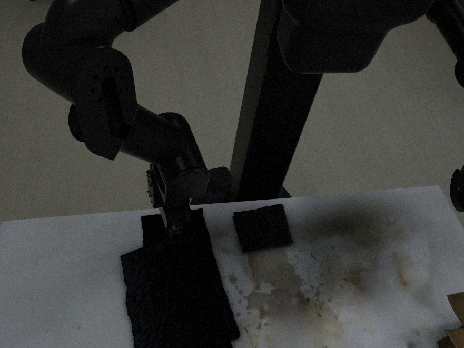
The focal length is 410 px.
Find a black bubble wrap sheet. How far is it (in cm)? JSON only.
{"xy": [183, 309], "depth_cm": 90.8}
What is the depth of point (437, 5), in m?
0.937
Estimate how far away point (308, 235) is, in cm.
107.3
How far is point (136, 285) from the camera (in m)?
0.932
